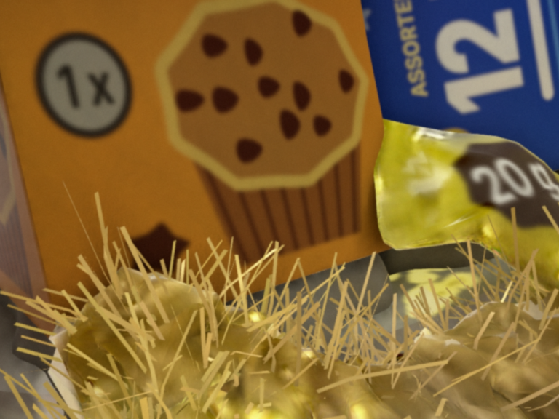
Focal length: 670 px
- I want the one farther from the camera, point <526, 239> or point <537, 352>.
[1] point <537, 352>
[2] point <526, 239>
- 2
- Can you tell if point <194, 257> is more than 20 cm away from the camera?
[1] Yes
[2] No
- 2
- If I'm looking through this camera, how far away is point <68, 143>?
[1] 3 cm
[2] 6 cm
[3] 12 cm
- 3
